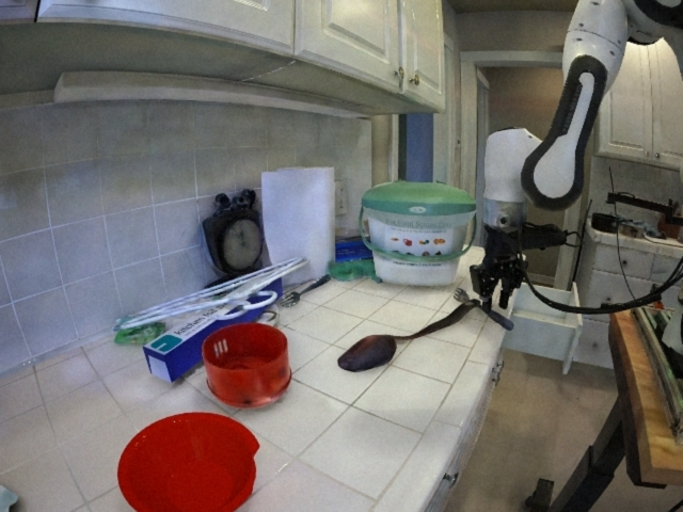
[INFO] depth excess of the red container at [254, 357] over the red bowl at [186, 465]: 0.19 meters
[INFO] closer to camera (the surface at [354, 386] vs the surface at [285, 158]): The surface at [354, 386]
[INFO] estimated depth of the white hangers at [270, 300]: 0.49 meters
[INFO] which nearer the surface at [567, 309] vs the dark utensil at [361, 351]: The surface at [567, 309]
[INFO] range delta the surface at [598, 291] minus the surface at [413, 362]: 1.00 meters
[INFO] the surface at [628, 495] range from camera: 0.78 meters
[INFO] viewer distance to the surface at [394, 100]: 0.88 meters
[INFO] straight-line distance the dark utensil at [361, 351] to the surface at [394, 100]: 0.72 meters
